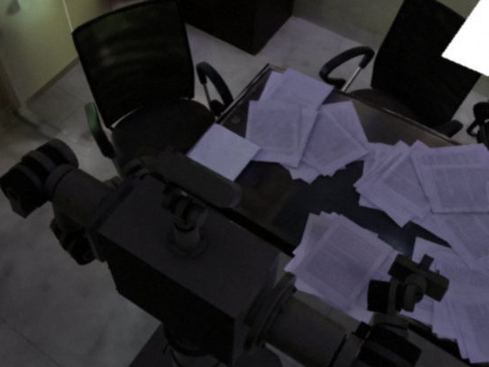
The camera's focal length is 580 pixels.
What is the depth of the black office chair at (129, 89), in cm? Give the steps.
Real size ≈ 52.8 cm
Endpoints: (85, 112), (192, 59)
Size in the image = √((192 − 85)² + (112 − 59)²) = 119 px
Depth = focal length × real size ÷ size in the image = 580 × 52.8 ÷ 119 = 257.3 cm
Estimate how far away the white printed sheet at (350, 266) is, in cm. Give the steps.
Real size ≈ 21.1 cm
Endpoints: (317, 241), (369, 280)
Size in the image = √((369 − 317)² + (280 − 241)²) = 65 px
Depth = focal length × real size ÷ size in the image = 580 × 21.1 ÷ 65 = 188.3 cm
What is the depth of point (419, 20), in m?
2.49
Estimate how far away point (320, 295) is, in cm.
187.7
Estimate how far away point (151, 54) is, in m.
2.54
